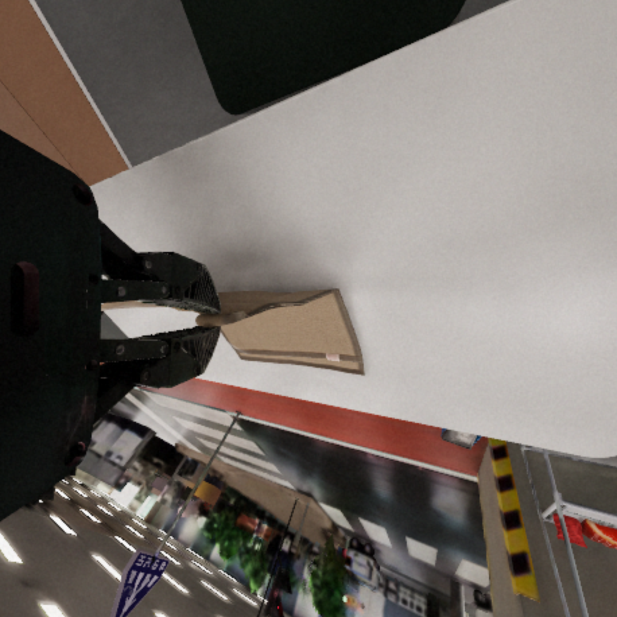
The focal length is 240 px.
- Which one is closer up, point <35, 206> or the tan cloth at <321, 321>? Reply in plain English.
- Of point <35, 206> and the tan cloth at <321, 321>, the camera is closer to point <35, 206>.
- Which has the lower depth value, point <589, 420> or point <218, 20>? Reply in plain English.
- Point <589, 420> and point <218, 20> differ in depth, and the closer of them is point <589, 420>.
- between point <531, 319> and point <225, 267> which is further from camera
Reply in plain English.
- As for point <531, 319> and point <225, 267>, the farther away is point <225, 267>.
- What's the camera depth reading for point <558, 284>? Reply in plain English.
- The photo places point <558, 284> at a depth of 10.6 in.
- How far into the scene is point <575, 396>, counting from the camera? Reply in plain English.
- The photo places point <575, 396> at a depth of 13.7 in.
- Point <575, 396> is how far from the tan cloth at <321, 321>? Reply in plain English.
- Between the tan cloth at <321, 321> and point <575, 396>, the distance is 15.0 in.
